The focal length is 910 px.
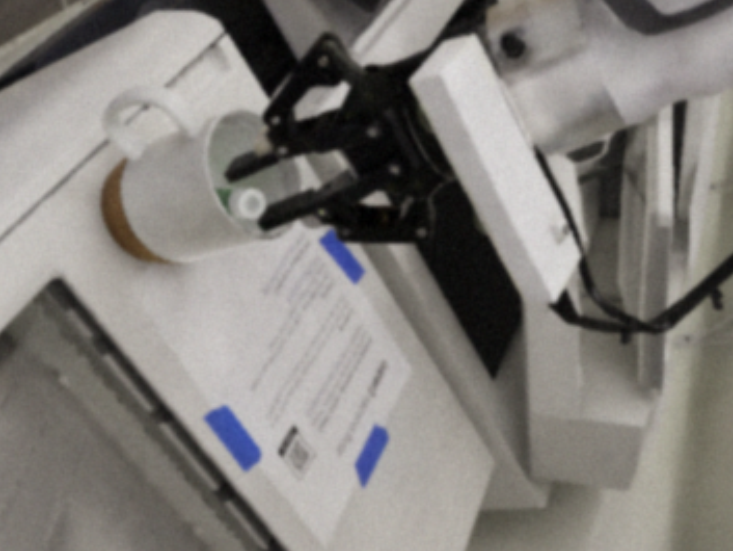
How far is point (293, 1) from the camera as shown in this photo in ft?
2.978

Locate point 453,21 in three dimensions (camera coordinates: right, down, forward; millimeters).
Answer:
(103, -300, 1067)

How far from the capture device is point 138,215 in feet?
1.950

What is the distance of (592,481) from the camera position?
990 mm

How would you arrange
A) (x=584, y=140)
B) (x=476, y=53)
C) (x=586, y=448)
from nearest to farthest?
(x=476, y=53) < (x=584, y=140) < (x=586, y=448)

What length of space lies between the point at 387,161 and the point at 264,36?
0.578m

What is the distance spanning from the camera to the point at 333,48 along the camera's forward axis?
1.623 ft

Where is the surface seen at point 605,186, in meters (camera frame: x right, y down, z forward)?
(0.308, -0.115, 1.164)

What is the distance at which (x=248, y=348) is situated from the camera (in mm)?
716

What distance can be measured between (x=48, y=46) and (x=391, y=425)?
1.729 feet

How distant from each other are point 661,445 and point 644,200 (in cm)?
42.1

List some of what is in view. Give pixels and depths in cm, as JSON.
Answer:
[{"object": "white printed paper", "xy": [270, 352], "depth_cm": 73.6}, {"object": "green marker", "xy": [241, 202], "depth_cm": 54.7}]

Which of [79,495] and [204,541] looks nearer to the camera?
[79,495]

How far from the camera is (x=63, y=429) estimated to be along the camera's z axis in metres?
0.674

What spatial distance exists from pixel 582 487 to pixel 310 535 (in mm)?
544

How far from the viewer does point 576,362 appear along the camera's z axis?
885 mm

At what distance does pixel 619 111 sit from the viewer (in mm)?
450

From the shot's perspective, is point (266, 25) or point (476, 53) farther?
point (266, 25)
